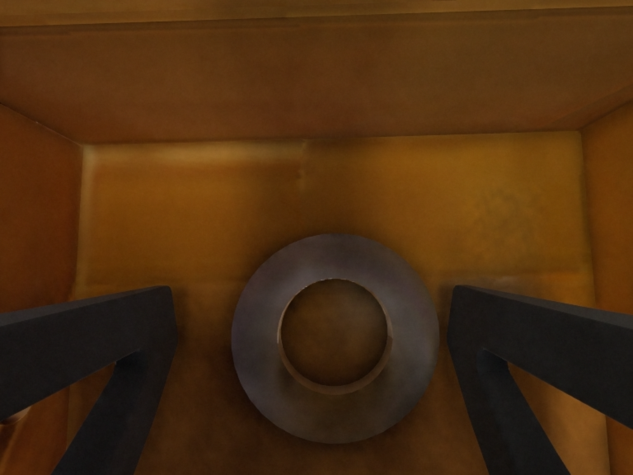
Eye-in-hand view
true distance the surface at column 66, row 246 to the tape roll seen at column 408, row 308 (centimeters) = 8
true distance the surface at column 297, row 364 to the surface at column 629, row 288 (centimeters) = 7
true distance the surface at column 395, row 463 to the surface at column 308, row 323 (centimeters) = 4
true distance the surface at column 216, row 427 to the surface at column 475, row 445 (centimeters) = 6
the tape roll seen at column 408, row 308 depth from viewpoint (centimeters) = 8
